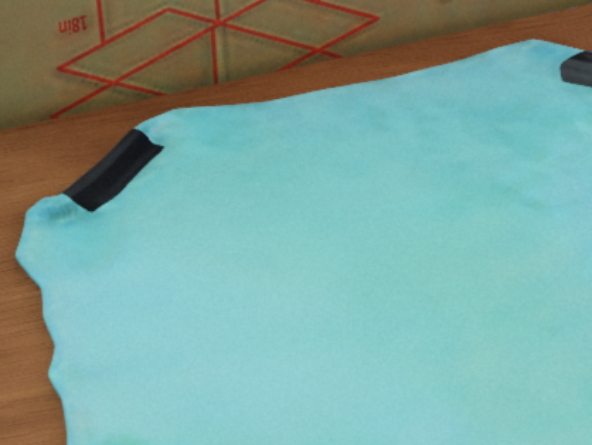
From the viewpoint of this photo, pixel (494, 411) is 48.9 cm away.
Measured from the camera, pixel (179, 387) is 50.7 cm away.
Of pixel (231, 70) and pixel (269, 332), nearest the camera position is pixel (269, 332).
